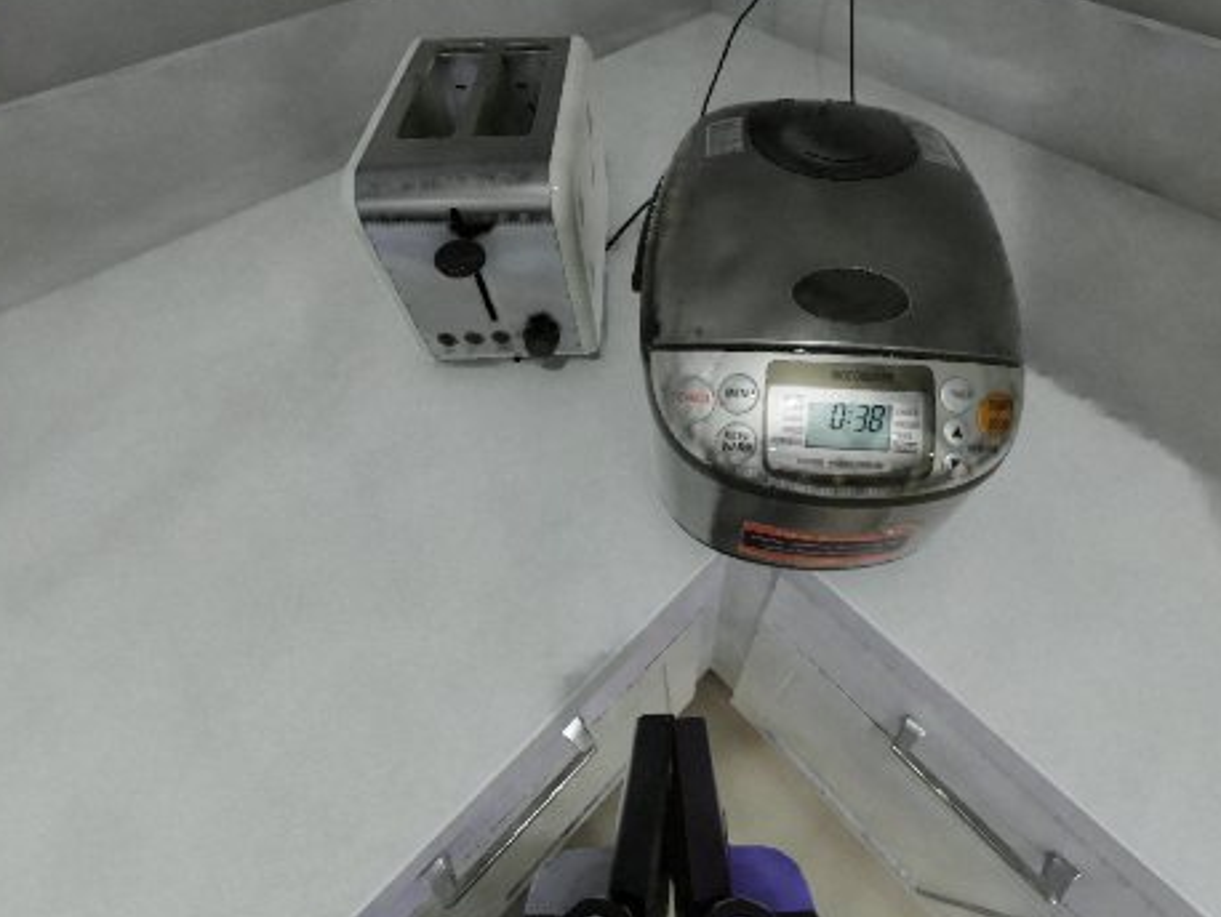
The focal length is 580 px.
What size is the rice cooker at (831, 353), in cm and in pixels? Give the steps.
Actual span ~ 30.6 cm
Edge pixels: (804, 99), (855, 570)
Apparent span = sqrt((855 - 804)**2 + (570 - 99)**2) = 474 px
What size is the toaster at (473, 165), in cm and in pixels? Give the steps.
Actual span ~ 26.9 cm
Edge pixels: (471, 37), (477, 356)
Apparent span = sqrt((477 - 471)**2 + (356 - 37)**2) = 319 px
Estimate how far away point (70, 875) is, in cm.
31.7
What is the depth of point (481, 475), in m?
0.46
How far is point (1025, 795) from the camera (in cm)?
42.8
